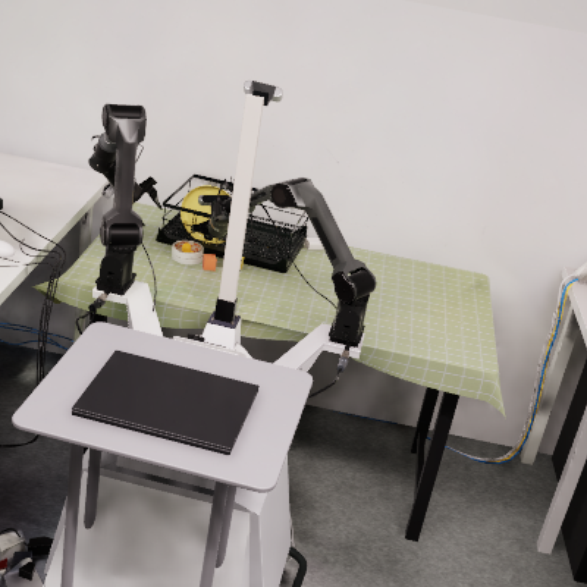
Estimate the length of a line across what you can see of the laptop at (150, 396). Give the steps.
Real size ≈ 31.9 cm
Edges: (91, 382), (244, 420)
Apparent size = √((244 - 91)² + (420 - 382)²) = 158 px
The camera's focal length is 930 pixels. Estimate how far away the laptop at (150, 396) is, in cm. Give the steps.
Distance from the camera = focal length · real size / apparent size = 930 · 31.9 / 158 = 187.8 cm
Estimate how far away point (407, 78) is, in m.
2.782
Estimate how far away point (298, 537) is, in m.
2.737
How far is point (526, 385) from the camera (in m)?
3.193
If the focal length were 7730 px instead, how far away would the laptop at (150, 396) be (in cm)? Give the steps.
Distance from the camera = focal length · real size / apparent size = 7730 · 31.9 / 158 = 1560.7 cm
